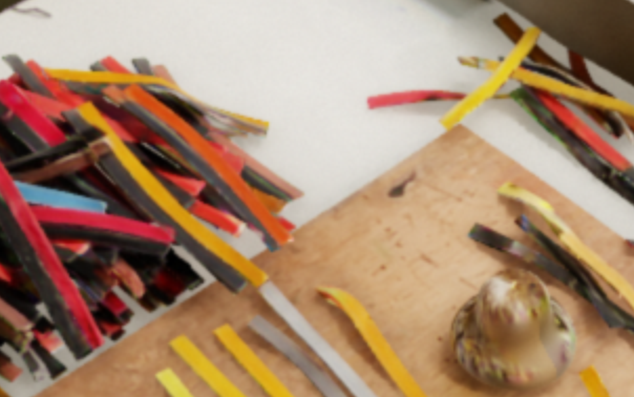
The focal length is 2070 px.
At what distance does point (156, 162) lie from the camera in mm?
1115

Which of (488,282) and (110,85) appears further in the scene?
(110,85)

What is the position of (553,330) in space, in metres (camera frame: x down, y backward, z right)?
(0.065, -1.019, 0.116)

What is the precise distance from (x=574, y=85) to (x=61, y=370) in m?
0.340

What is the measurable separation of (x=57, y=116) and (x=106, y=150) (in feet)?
0.147

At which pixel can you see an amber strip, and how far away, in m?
(378, 341), 1.035 m

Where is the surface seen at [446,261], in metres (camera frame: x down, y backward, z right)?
(0.033, -1.081, 0.067)

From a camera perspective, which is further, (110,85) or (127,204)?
(110,85)

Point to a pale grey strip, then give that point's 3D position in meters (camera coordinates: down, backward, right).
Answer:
(341, 366), at (0.083, -1.029, 0.012)

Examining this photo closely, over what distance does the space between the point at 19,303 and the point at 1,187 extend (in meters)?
0.063

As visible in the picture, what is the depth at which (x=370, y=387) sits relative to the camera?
102.2 cm

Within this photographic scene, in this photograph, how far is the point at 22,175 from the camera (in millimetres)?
1073

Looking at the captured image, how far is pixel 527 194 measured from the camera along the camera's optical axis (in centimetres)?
110.4

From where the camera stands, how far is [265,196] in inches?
43.14

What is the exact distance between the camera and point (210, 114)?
1.148m

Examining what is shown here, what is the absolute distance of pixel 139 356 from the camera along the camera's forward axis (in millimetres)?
1038

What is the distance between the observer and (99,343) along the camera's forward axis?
1.034 m

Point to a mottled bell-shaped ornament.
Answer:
[532,332]

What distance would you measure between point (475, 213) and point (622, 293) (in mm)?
100
